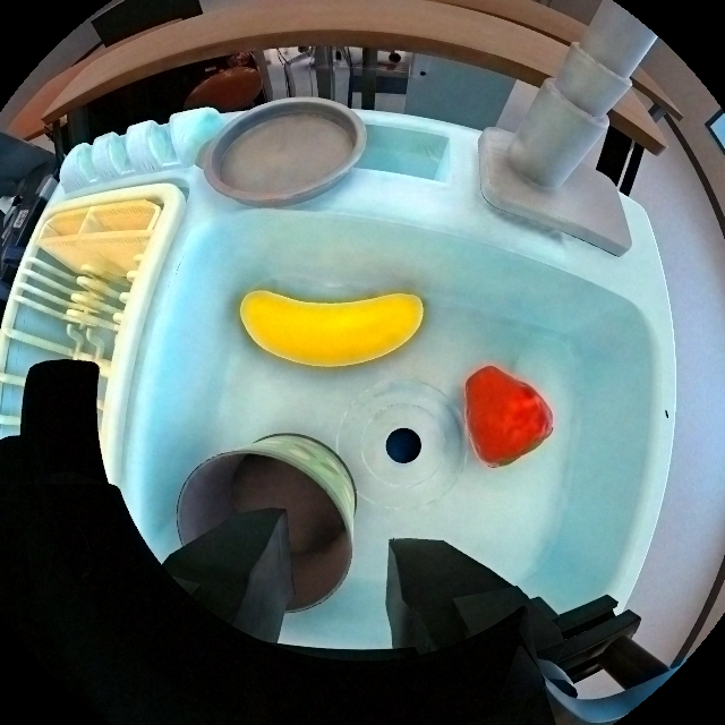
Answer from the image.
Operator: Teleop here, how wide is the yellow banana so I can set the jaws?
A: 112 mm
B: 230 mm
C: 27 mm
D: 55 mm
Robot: C
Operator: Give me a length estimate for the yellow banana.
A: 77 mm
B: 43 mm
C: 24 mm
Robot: A
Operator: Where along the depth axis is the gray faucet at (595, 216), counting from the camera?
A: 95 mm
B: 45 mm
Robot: A
